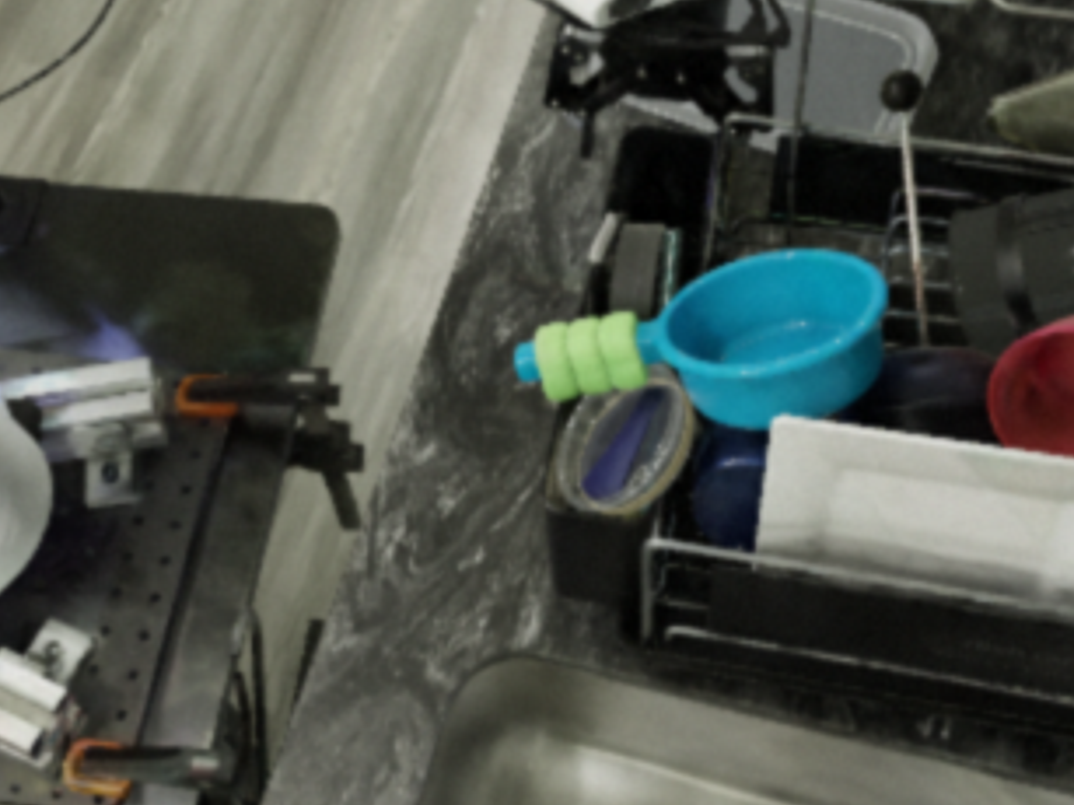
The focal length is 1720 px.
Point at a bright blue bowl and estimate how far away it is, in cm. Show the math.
Location: (802, 358)
Endpoints: (542, 386), (881, 318)
Apparent span = sqrt((881 - 542)^2 + (386 - 318)^2) = 346 px
Physical span ≈ 17.5 cm
Distance = focal length * physical span / apparent span = 1720 * 17.5 / 346 = 87.0 cm
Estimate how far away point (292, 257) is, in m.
1.23
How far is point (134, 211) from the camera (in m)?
1.27
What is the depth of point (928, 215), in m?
1.05
